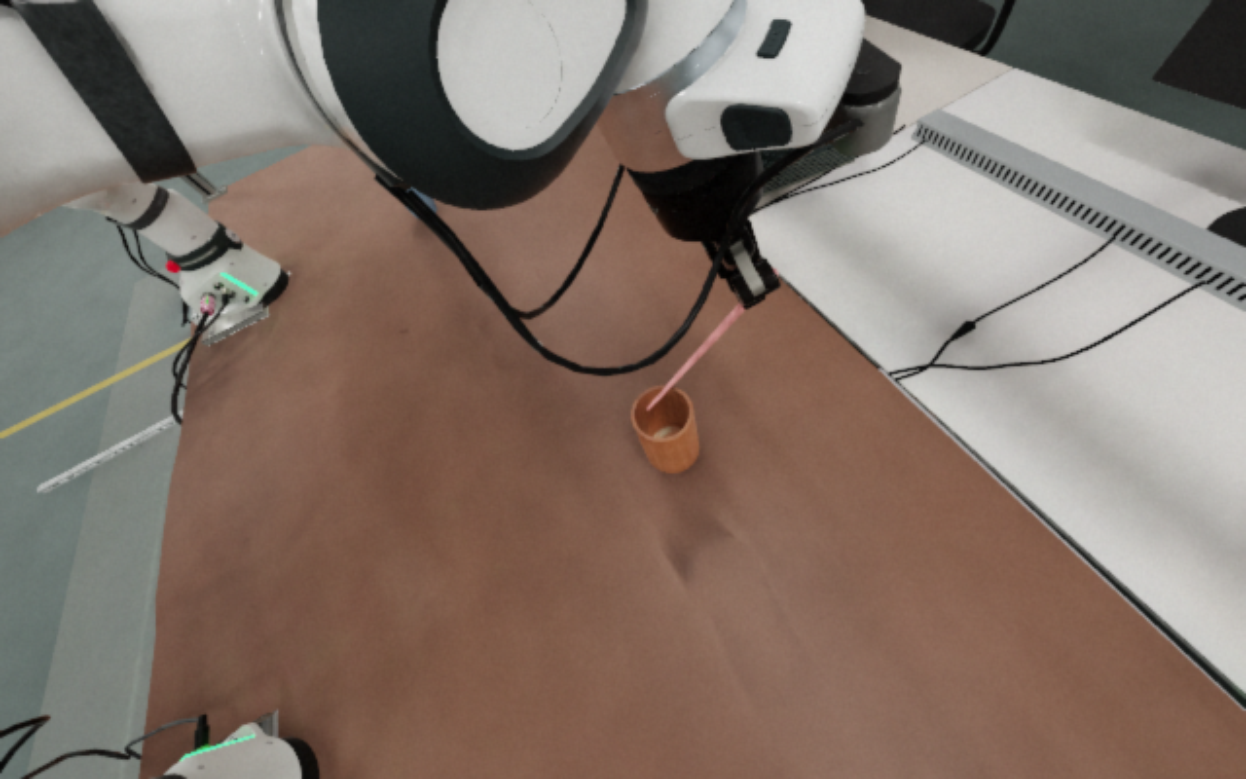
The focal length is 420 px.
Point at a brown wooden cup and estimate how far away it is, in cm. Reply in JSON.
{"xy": [668, 425], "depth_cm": 65.6}
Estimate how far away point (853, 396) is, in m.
0.627
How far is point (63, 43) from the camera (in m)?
0.143
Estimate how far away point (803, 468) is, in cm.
59.3
